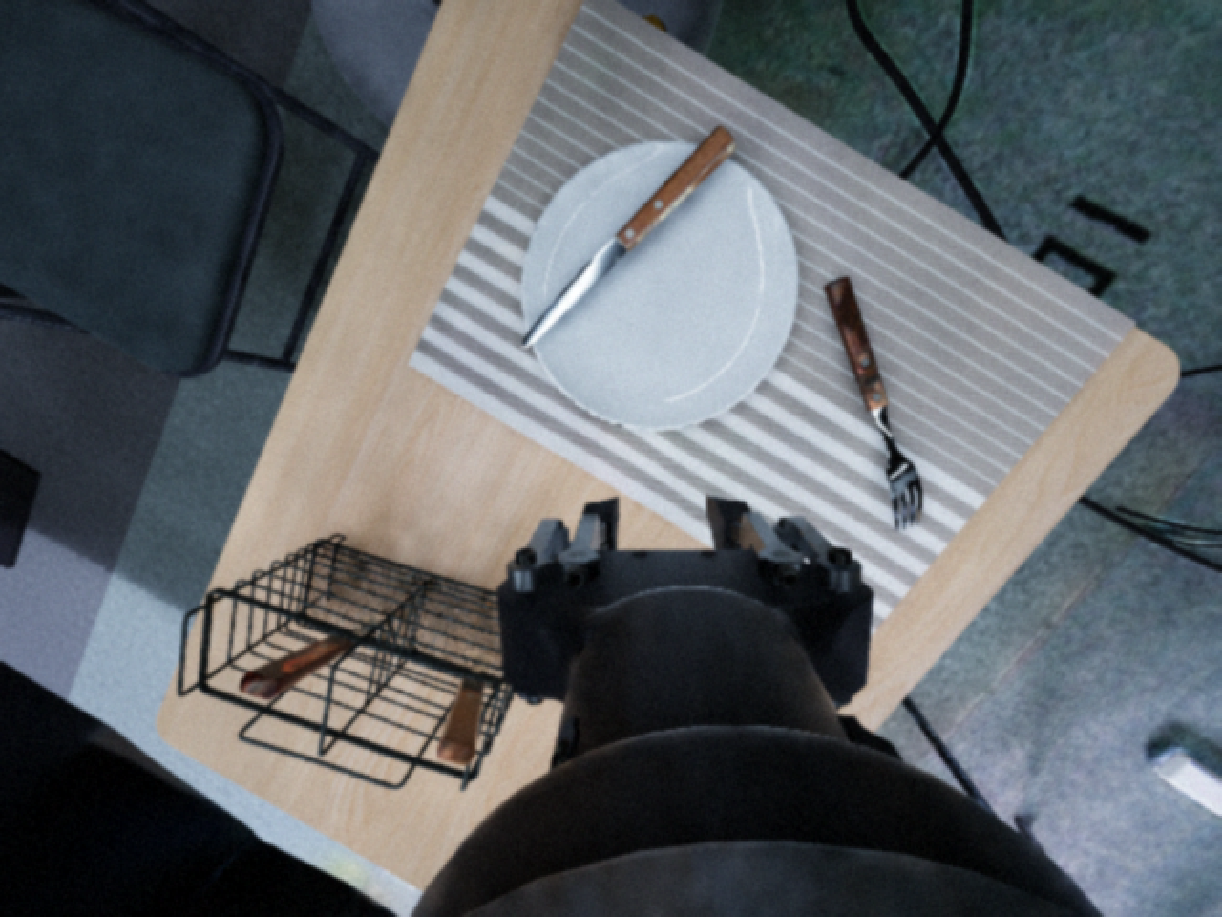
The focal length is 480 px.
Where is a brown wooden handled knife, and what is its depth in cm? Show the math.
Pixel: (674, 186)
Edge pixels: (521, 343), (731, 133)
Apparent span = √((731 - 521)² + (343 - 133)²) = 297 px
Actual span ≈ 20.1 cm
Distance = focal length · actual span / apparent span = 480 · 20.1 / 297 = 32.5 cm
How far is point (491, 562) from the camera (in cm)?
43.0
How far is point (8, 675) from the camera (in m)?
1.06
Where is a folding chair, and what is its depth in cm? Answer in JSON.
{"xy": [176, 178], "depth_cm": 55.8}
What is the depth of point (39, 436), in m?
1.17
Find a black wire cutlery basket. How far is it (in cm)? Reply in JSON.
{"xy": [466, 780], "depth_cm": 30.2}
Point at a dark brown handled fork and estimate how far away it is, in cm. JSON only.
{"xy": [848, 319], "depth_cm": 34.5}
